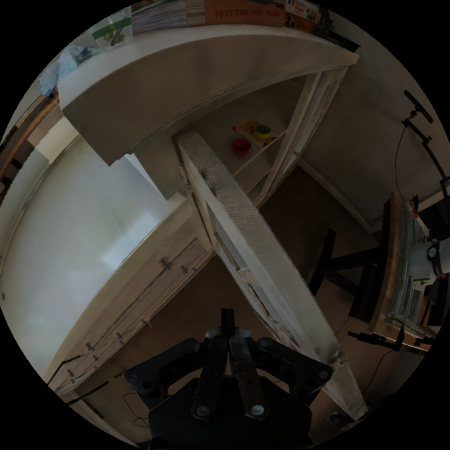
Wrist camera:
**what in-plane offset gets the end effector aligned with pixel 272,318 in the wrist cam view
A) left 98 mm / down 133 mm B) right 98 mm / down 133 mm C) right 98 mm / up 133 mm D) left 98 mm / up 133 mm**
B

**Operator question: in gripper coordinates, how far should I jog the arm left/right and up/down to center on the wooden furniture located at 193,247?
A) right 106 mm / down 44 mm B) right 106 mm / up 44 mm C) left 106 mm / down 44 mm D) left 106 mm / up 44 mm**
C

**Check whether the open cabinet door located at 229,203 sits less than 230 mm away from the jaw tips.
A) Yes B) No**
A

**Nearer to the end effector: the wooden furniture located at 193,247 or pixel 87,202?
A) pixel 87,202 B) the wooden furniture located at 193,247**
A

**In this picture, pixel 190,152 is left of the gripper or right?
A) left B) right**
A

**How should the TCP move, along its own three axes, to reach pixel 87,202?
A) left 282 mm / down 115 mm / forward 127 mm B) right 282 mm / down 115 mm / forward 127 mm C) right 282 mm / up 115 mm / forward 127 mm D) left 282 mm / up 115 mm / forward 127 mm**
D

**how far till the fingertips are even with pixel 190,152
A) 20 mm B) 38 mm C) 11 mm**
B

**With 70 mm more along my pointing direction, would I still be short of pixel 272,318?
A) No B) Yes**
B

